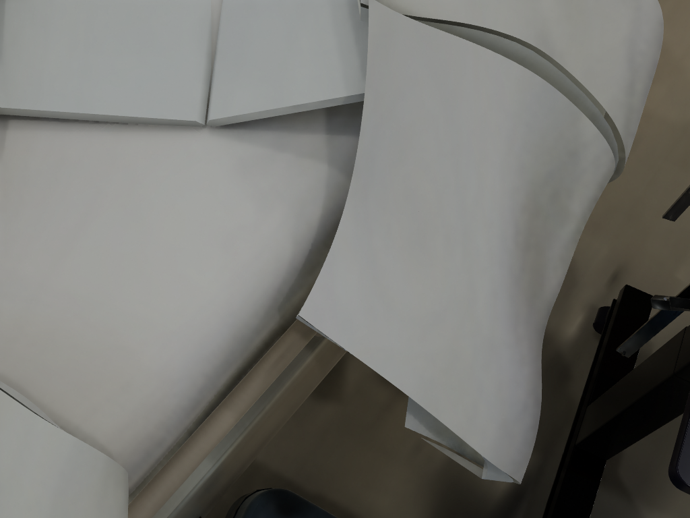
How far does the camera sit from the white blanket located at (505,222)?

The depth is 738 mm.

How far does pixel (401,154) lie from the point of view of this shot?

Depth: 760 mm.

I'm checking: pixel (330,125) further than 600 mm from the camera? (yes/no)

Yes.

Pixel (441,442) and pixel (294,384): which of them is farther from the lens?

My answer is pixel (294,384).

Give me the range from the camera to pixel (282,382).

I'd estimate 959 mm.

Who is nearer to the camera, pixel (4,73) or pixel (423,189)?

pixel (423,189)

